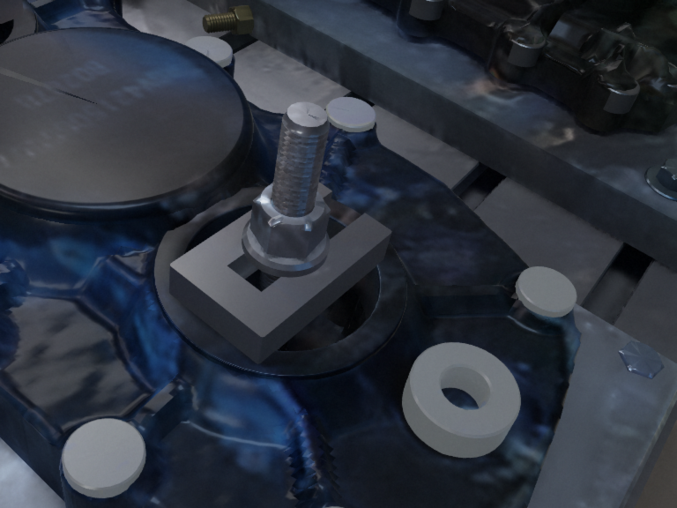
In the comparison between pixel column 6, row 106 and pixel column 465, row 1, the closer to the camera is pixel column 6, row 106.
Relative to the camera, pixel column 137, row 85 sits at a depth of 34 cm.
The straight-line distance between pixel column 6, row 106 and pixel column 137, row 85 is 5 cm.
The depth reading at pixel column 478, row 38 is 52 cm.
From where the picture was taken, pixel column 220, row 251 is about 28 cm away.
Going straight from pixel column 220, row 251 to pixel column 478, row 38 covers 31 cm.
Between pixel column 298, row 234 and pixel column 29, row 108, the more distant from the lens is pixel column 29, row 108.
